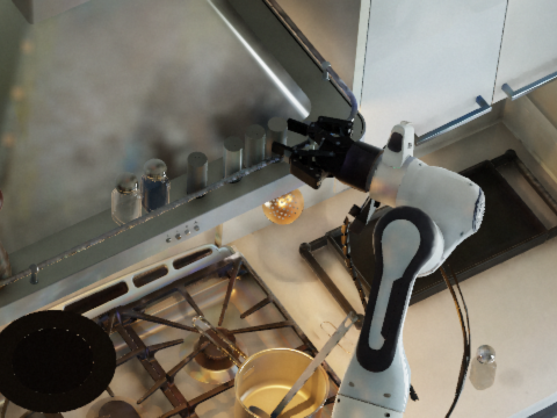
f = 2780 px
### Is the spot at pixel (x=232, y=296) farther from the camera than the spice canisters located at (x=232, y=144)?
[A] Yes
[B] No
A

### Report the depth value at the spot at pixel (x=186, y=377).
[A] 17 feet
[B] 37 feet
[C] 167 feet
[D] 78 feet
A

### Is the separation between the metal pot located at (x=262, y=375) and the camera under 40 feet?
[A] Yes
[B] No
A

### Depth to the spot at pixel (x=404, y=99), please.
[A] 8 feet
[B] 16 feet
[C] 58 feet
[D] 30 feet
B

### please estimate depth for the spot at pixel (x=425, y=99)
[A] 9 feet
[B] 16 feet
B

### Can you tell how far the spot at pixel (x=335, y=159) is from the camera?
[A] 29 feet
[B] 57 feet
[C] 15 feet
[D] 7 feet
C

